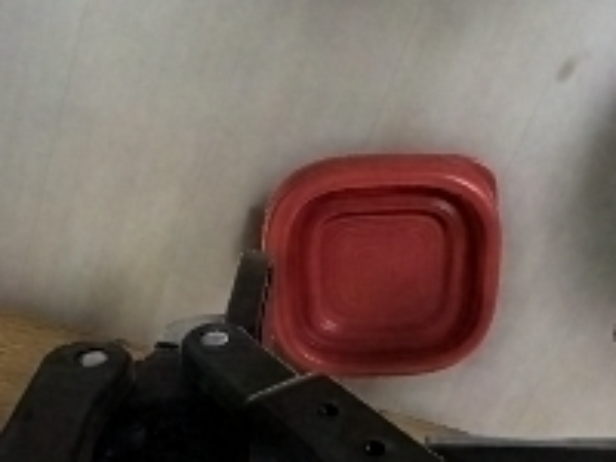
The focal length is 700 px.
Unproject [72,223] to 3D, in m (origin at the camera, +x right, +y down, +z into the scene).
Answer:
(-0.068, -0.002, 0.203)

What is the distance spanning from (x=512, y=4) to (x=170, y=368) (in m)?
0.130

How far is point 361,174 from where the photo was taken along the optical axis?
0.187 meters

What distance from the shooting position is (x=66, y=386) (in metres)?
0.101

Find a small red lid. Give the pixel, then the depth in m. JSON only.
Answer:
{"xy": [371, 300], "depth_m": 0.208}

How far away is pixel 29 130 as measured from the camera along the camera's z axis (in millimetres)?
192

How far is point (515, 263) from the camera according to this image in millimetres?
211

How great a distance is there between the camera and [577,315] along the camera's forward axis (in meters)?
0.218

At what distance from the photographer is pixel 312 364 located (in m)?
0.209

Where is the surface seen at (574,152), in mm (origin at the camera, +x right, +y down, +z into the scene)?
(75, -22, 198)

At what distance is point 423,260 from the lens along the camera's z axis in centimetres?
20.4

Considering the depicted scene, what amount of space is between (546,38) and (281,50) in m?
0.070

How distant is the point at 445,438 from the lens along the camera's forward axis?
98 mm
